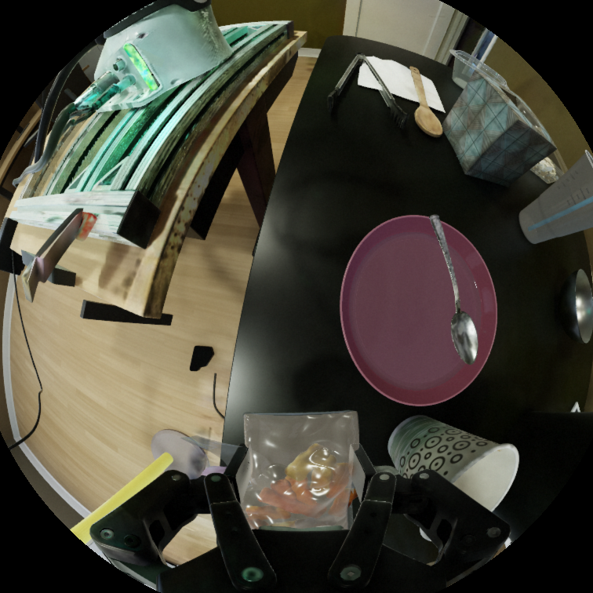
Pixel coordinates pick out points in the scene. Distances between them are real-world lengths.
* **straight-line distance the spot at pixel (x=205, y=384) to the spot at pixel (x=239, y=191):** 36.8 inches.
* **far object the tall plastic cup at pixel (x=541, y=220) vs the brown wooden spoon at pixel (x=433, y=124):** The brown wooden spoon.
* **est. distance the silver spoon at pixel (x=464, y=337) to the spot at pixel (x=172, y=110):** 15.1 inches.
